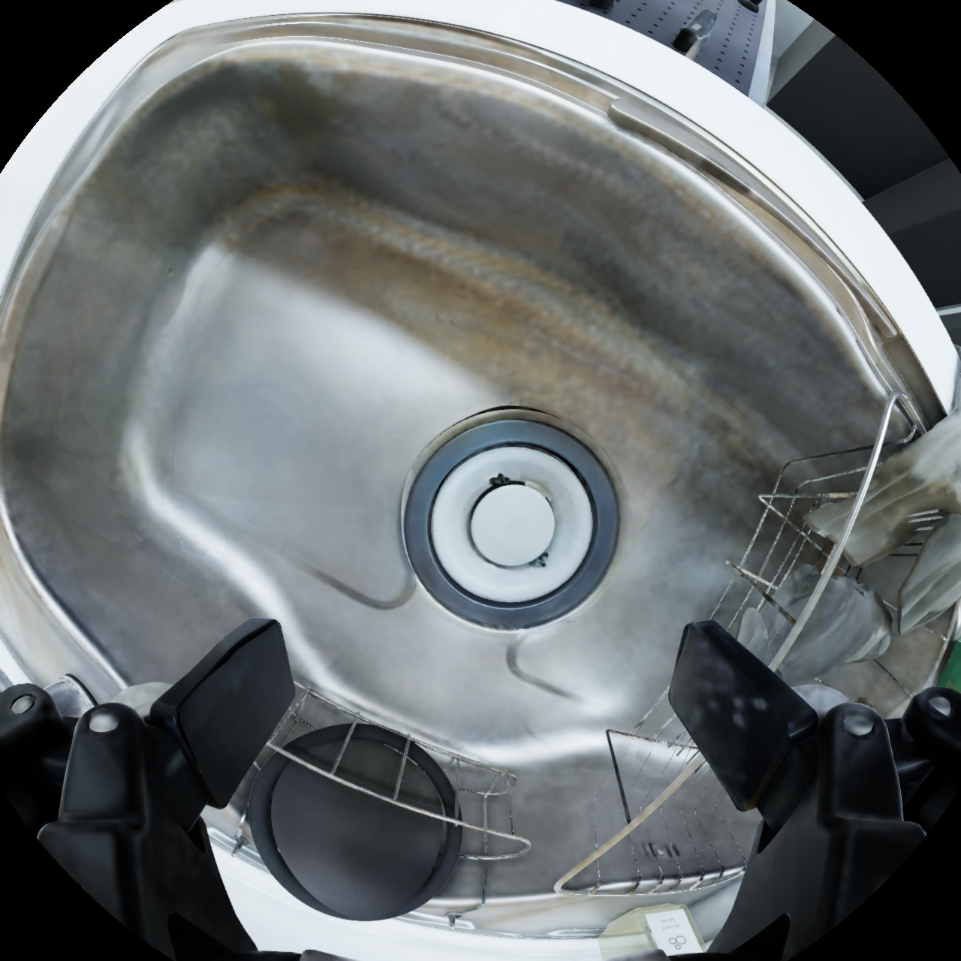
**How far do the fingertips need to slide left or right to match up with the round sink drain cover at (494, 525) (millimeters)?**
right by 12 millimeters

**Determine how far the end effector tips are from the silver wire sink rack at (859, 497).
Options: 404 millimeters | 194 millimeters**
194 millimeters

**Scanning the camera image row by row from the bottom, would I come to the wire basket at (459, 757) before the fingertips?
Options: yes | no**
yes

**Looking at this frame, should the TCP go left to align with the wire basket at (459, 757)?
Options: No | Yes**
Yes

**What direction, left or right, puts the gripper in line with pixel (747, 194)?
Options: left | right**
right

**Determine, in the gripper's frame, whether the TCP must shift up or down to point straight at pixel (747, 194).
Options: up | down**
up

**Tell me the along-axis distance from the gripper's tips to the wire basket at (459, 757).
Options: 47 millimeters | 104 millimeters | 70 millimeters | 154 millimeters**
154 millimeters

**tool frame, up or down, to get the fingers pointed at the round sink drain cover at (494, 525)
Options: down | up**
down

